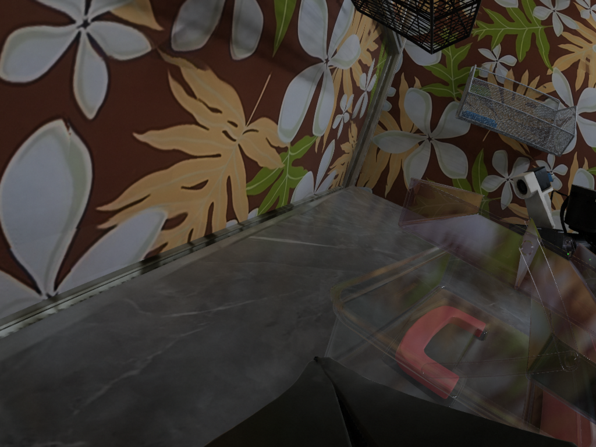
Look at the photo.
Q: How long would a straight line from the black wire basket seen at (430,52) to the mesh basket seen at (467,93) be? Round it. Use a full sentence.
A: Going straight from the black wire basket seen at (430,52) to the mesh basket seen at (467,93) covers 24 centimeters.
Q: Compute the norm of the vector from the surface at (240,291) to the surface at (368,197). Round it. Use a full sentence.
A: The actual distance between the surface at (240,291) and the surface at (368,197) is close to 51 centimeters.
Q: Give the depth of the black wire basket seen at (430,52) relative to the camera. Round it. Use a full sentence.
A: The distance from the camera to the black wire basket seen at (430,52) is 33 centimeters.
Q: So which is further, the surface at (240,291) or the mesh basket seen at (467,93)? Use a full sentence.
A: Of the surface at (240,291) and the mesh basket seen at (467,93), the one sitting further away is the mesh basket seen at (467,93).
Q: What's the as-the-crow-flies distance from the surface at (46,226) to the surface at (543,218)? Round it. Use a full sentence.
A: The surface at (543,218) lies at a distance from the surface at (46,226) of about 51 centimeters.
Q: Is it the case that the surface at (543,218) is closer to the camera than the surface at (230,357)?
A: no
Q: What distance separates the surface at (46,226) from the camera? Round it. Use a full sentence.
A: From the viewpoint of this photo, the surface at (46,226) is 14 centimeters away.
